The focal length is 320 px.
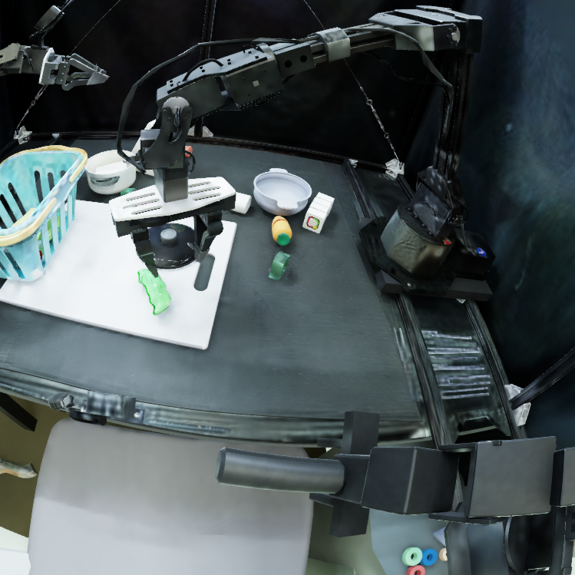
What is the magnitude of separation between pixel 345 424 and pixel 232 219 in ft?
1.559

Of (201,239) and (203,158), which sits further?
(203,158)

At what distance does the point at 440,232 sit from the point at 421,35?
0.333 meters

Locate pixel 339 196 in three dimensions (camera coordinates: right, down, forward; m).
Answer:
(0.130, -0.222, 0.767)

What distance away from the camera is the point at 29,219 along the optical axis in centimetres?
31.9

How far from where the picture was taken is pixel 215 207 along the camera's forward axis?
377 mm

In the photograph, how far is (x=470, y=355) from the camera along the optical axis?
51.3 centimetres

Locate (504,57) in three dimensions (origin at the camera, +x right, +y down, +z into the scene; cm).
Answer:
(46.6, -46.6, 44.7)

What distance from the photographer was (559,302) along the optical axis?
0.396m

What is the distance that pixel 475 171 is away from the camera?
61.8 centimetres

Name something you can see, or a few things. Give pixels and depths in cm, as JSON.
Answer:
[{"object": "green pea pod", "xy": [159, 299], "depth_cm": 40.8}, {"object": "grey-blue pot", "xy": [292, 192], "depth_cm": 69.2}]

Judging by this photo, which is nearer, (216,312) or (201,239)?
(201,239)

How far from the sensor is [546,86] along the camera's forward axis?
39.7cm

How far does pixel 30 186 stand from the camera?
0.463 m

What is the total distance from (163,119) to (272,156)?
0.626 meters

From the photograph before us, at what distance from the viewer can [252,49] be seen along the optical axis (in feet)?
0.836

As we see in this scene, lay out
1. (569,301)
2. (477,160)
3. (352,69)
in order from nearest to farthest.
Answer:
(569,301)
(477,160)
(352,69)

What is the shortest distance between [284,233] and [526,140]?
1.816ft
